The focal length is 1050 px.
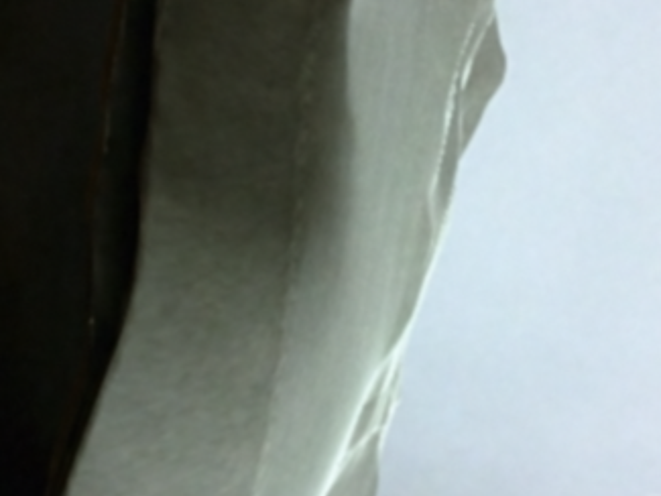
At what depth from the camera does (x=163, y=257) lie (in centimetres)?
9.0

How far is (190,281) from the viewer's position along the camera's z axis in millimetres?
92

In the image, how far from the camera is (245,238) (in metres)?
0.099

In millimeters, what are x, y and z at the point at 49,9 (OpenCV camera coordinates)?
(-45, -38, 164)

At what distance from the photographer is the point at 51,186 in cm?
17.3

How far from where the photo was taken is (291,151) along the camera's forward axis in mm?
103

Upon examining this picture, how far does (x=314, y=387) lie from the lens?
0.130 meters

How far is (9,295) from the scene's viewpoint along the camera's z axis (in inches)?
6.42

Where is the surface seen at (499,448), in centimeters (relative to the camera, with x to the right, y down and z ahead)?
(7.9, 9.4, 49.7)

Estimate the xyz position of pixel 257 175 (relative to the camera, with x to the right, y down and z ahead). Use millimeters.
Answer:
(-7, -7, 98)

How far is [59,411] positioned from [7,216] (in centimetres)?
4.7

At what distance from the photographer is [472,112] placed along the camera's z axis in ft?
0.972

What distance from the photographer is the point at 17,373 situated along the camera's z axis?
170 mm
